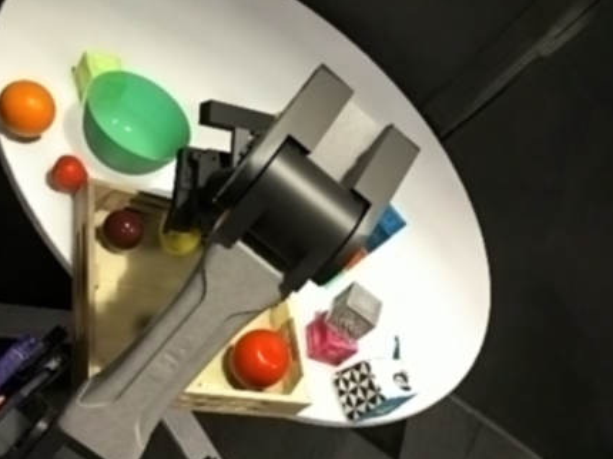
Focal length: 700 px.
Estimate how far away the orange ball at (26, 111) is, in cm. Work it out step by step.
True span ≈ 7.1 cm
Edges: (26, 80), (26, 136)
Span in pixels = 136 - 80 = 56 px
Distance from the camera = focal length · true span / span in pixels = 700 · 7.1 / 56 = 88.8 cm
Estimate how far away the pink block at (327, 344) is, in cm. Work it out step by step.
True span ≈ 7.7 cm
Edges: (308, 324), (344, 361)
Span in pixels = √((344 - 308)² + (361 - 324)²) = 52 px
Distance from the camera = focal length · true span / span in pixels = 700 · 7.7 / 52 = 103.7 cm
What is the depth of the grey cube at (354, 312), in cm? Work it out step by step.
True span ≈ 7.6 cm
Edges: (338, 334), (370, 292)
Span in pixels = √((370 - 338)² + (334 - 292)²) = 53 px
Distance from the camera = focal length · true span / span in pixels = 700 · 7.6 / 53 = 100.4 cm
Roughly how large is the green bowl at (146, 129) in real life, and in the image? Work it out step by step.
True span ≈ 15.1 cm
Edges: (89, 83), (169, 163)
Span in pixels = √((169 - 89)² + (163 - 83)²) = 113 px
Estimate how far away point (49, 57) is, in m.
1.031
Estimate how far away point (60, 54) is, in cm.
104.8
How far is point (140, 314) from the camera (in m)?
0.885
